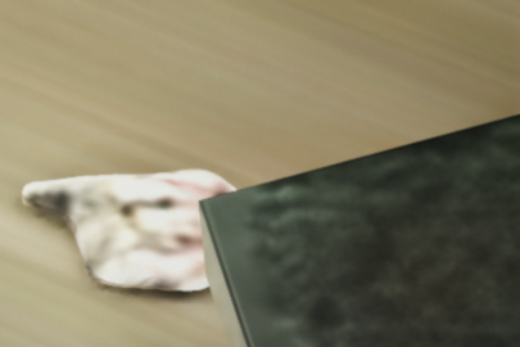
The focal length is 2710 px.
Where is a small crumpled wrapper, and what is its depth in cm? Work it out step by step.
Pixel: (149, 215)
Endpoints: (127, 174), (135, 287)
Apparent span = sqrt((135 - 127)^2 + (287 - 174)^2) = 113 px
Physical span ≈ 2.2 cm
Depth = focal length * physical span / apparent span = 2710 * 2.2 / 113 = 52.8 cm
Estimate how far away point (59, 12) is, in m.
0.531
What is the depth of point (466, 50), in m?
0.519
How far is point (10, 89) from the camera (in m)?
0.523
